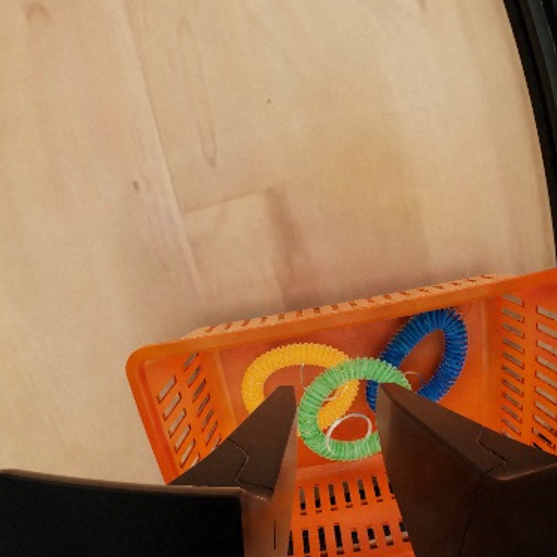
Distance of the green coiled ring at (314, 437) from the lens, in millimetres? I'd say 185mm.
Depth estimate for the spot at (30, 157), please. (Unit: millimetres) It's roughly 178mm from the lens.
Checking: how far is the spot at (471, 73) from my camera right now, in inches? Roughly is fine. 7in or so.
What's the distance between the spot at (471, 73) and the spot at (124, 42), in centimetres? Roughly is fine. Roughly 15cm in a straight line.
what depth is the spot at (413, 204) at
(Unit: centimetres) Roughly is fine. Roughly 18cm.
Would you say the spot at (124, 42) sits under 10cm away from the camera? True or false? false
